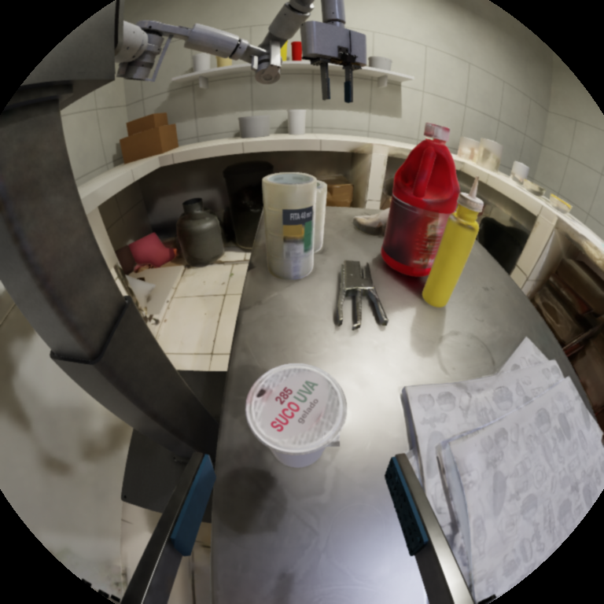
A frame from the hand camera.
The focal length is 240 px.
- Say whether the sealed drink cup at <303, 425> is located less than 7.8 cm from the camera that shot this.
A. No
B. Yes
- A.
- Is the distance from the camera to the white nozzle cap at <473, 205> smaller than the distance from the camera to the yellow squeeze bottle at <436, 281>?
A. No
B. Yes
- B.
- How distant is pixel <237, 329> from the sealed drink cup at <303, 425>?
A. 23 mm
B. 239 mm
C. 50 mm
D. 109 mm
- B.
